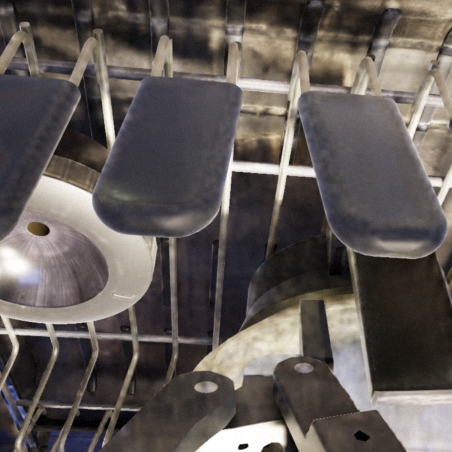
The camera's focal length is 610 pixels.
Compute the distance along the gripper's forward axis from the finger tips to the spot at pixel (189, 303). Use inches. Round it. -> The spot at pixel (189, 303) is 9 in ahead.
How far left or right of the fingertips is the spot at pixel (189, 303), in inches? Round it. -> Probably 4 in left.
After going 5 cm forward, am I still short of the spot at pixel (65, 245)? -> yes
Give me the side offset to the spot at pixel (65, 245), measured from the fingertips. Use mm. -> 118 mm left, roughly.
